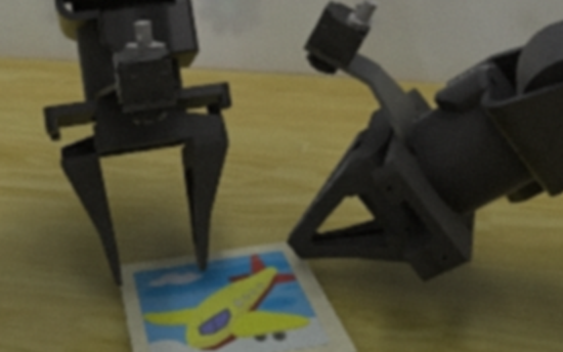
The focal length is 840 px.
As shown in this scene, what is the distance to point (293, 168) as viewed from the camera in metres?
0.627

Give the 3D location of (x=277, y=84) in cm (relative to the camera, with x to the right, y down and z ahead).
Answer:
(-0.4, -8.5, 78.0)

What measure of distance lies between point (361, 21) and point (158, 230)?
207 millimetres

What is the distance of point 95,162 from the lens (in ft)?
1.453

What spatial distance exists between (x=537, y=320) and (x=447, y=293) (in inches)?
1.95

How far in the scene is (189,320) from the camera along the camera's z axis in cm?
45.7

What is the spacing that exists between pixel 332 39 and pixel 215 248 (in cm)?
16.9

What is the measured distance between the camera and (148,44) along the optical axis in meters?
0.391

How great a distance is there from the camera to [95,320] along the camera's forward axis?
0.464 meters

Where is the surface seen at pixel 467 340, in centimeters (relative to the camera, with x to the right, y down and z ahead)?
(9.6, 8.5, 45.3)

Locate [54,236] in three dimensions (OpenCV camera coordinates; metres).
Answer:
(-0.146, 0.038, 0.540)

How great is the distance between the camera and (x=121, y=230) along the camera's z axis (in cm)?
54.8

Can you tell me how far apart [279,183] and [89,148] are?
17.9 cm

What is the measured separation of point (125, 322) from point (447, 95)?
0.210 meters

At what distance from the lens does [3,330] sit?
455 millimetres

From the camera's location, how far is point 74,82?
30.88 inches

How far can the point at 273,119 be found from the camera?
70.8 centimetres

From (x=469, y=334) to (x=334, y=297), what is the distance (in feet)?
0.248
